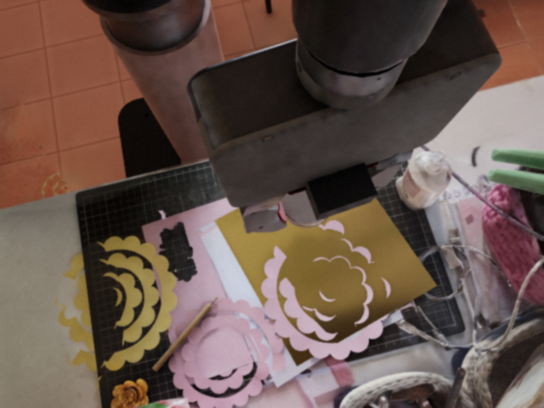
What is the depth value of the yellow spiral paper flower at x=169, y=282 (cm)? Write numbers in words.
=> fifty-nine centimetres
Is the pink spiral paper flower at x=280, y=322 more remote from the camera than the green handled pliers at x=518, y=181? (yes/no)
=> yes
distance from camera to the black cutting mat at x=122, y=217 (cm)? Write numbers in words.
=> sixty-one centimetres
